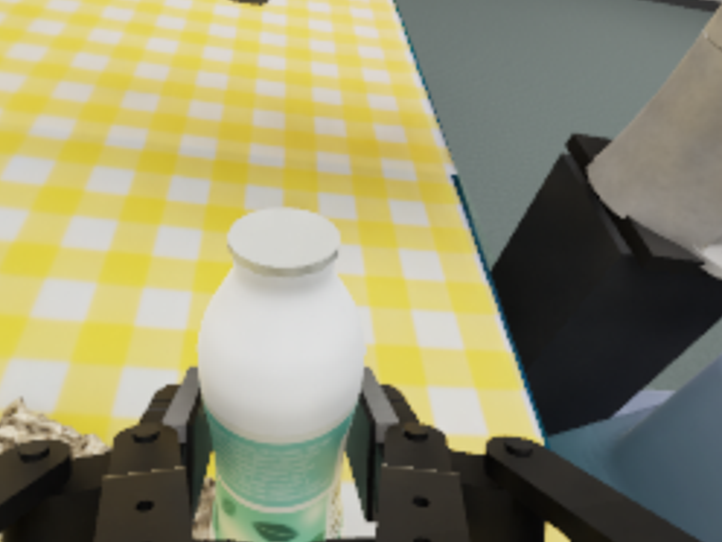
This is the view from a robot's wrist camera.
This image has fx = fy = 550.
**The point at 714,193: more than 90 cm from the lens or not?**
no

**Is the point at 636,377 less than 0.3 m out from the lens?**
no

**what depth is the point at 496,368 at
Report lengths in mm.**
342

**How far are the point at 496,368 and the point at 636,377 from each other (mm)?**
343

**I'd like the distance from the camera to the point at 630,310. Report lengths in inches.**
21

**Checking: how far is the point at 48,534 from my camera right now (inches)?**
4

